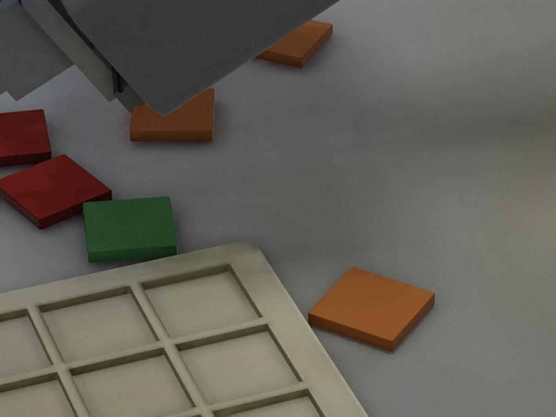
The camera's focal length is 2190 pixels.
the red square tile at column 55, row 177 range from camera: 63.0 centimetres.
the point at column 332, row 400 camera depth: 54.1 centimetres.
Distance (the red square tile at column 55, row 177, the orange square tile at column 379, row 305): 11.1 centimetres.
